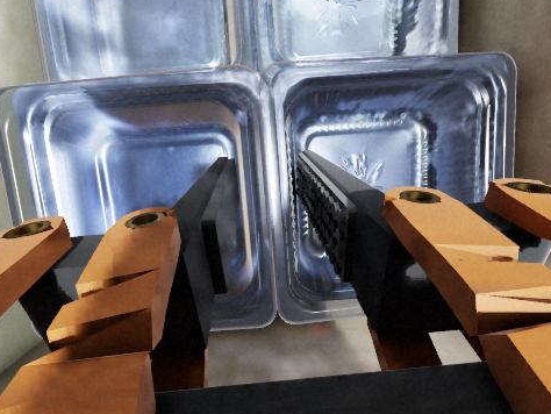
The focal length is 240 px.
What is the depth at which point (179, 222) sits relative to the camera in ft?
0.155

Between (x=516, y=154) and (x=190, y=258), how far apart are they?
0.480 ft

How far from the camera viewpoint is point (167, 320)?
0.041 metres

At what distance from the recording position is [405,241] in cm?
3.5

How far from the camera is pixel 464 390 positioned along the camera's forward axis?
0.019m

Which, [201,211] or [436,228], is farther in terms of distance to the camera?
[201,211]

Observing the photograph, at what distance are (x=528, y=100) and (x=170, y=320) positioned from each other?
0.513ft

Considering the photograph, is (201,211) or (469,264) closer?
(469,264)

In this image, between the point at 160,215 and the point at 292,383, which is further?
the point at 160,215

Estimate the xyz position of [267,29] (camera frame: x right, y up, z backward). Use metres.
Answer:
(-0.005, 0.088, -0.120)

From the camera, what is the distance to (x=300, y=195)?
10.4 centimetres

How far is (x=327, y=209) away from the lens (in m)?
0.067

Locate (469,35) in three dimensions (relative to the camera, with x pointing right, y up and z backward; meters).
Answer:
(0.100, 0.089, -0.131)

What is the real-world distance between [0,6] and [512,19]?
22.8cm

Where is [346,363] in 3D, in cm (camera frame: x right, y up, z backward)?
(2.6, -5.9, -9.1)

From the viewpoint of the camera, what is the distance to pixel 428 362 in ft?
0.142

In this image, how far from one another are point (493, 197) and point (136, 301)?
0.057 metres

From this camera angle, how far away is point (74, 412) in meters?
0.014

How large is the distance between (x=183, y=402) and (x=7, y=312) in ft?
0.445

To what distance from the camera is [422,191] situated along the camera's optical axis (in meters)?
0.044
